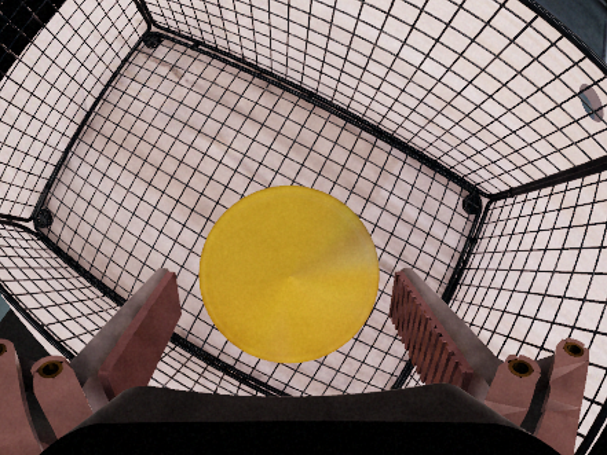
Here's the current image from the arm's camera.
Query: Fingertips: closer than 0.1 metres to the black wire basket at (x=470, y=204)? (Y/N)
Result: N
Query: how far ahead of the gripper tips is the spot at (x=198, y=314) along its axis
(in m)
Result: 0.067 metres
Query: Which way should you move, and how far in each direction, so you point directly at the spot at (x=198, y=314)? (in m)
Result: left by 0.058 metres; down by 0.064 metres
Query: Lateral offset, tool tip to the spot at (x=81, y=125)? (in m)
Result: left by 0.166 metres
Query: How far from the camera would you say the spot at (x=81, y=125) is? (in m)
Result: 0.232 metres
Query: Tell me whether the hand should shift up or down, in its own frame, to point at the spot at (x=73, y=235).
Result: down
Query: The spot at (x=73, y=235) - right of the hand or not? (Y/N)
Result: N
